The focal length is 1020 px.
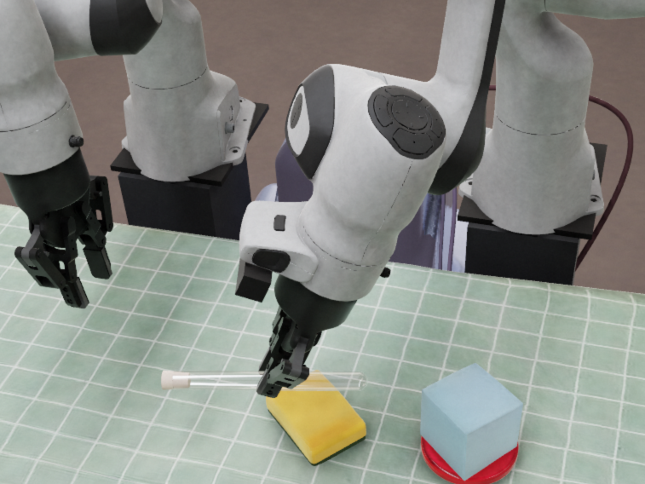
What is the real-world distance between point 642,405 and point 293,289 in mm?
420

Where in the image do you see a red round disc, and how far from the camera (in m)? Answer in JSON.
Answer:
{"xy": [432, 462], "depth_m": 1.016}

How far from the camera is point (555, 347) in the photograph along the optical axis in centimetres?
114.7

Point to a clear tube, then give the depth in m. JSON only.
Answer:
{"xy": [197, 377], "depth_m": 1.022}

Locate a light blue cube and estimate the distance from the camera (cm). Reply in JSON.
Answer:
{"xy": [466, 427], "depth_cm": 96.1}

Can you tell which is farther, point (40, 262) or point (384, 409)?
point (384, 409)

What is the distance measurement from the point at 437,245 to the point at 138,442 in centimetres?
61.1

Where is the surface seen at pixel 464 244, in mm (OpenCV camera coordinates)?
(256, 4, 1840)

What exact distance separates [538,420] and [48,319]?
1.924 ft

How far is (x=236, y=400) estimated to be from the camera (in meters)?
1.11

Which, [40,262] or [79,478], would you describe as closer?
[40,262]

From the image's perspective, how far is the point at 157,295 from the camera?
1245mm

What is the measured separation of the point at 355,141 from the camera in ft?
2.65

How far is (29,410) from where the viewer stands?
110.8cm

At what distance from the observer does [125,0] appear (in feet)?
2.99

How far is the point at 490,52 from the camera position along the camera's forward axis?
903mm

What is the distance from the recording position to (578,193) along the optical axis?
1.29 metres

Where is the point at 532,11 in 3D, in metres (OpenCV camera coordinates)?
(0.233, -0.255, 1.142)

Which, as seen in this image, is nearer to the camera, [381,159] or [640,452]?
[381,159]

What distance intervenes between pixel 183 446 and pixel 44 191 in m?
0.31
